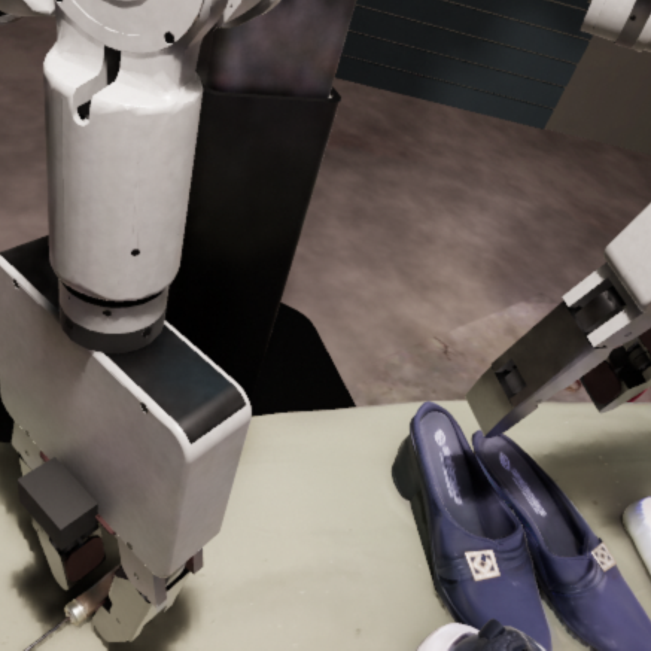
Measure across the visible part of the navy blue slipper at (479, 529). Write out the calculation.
Actual span ≈ 8.7 cm
Endpoints: (424, 551), (515, 515)
Span in pixels = √((515 - 424)² + (551 - 515)²) = 98 px
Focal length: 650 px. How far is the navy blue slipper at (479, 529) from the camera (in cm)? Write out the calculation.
Distance = focal length × actual span / span in pixels = 650 × 8.7 / 98 = 57.7 cm
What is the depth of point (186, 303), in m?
0.734
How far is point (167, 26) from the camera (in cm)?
20.6
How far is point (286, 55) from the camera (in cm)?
58.2
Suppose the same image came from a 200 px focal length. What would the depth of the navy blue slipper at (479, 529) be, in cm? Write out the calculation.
Distance = focal length × actual span / span in pixels = 200 × 8.7 / 98 = 17.8 cm
